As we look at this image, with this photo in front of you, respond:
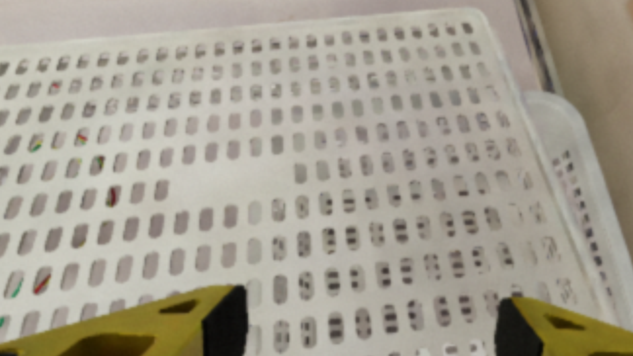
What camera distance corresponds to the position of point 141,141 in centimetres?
22.1

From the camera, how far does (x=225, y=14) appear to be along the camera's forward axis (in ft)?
1.847

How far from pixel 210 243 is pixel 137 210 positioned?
35 millimetres

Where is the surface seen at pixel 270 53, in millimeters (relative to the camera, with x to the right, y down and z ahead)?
(-21, -67, 240)

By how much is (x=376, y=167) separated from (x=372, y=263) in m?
0.042

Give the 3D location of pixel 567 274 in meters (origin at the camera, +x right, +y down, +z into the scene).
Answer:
(0.097, 0.035, 0.171)

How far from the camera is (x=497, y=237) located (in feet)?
0.593

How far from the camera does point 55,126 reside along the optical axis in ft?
0.753

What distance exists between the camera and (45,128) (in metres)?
0.230

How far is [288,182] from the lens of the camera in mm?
203

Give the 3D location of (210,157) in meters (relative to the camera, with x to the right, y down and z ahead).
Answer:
(-0.100, -0.027, 0.495)

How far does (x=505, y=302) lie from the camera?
0.088 m

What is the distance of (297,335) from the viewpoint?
174 millimetres

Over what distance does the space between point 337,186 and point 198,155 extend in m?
0.063

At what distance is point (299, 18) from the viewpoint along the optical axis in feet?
1.799
